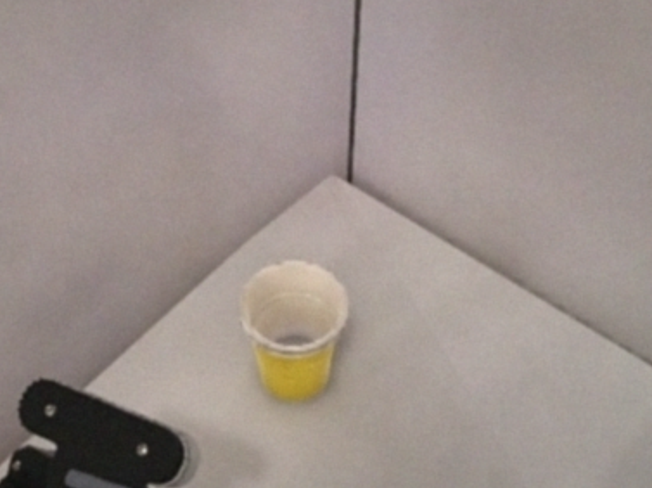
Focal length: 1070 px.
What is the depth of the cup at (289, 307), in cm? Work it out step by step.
Real size ≈ 7.3 cm
Endpoints: (239, 307), (349, 307)
Size in pixels = 349 - 239 = 110 px
Depth = focal length · real size / size in pixels = 1070 · 7.3 / 110 = 71.0 cm
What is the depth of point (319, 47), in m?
0.762
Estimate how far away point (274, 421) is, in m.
0.758
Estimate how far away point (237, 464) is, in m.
0.741
